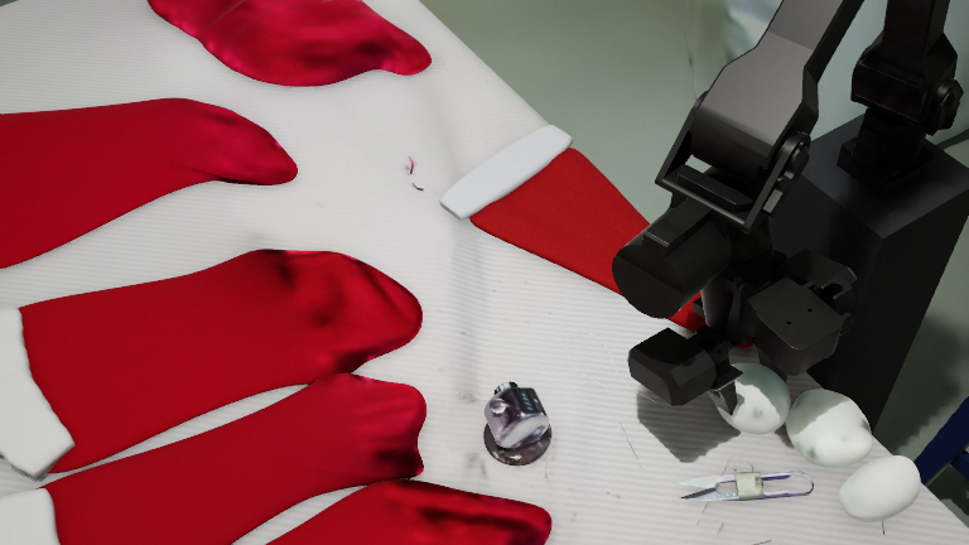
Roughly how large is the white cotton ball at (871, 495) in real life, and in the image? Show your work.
Physical span ~ 6.1 cm
Endpoints: (845, 511), (917, 468)
Span in the image = sqrt((917 - 845)**2 + (511 - 468)**2) = 84 px
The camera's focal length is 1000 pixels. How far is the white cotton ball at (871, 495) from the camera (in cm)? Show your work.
Distance from the camera = focal length * physical span / span in the image = 1000 * 6.1 / 84 = 72.6 cm
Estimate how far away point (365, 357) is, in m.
0.891
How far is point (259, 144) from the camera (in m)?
1.084
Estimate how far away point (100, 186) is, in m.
1.047
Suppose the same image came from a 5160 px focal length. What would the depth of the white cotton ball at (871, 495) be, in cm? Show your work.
Distance from the camera = focal length * physical span / span in the image = 5160 * 6.1 / 84 = 374.7 cm
